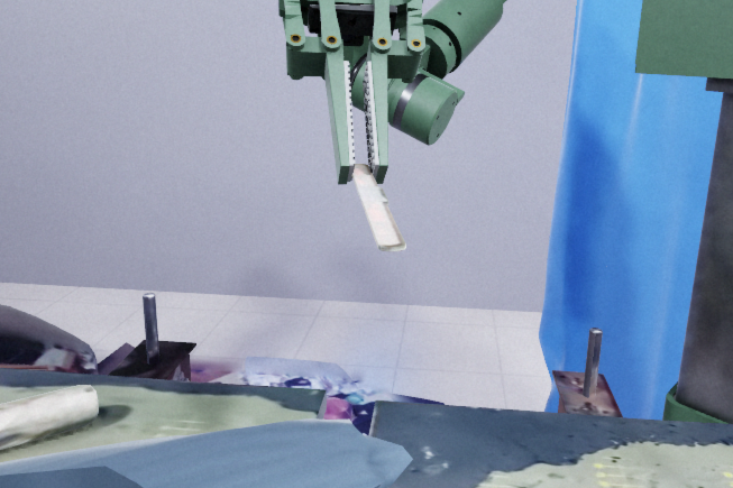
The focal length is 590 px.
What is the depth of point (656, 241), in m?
1.428
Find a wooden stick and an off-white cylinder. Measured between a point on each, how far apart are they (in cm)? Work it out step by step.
Wooden stick: pixel (390, 231), depth ≈ 24.0 cm
Off-white cylinder: pixel (42, 417), depth ≈ 47.2 cm
Gap across the image ≈ 33.7 cm
Depth gap = 47.2 − 24.0 = 23.2 cm
Distance = √(gap across the image² + depth gap²) = √(33.7² + 23.2²) = 40.9 cm
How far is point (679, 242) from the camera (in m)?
1.532
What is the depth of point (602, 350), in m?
1.377
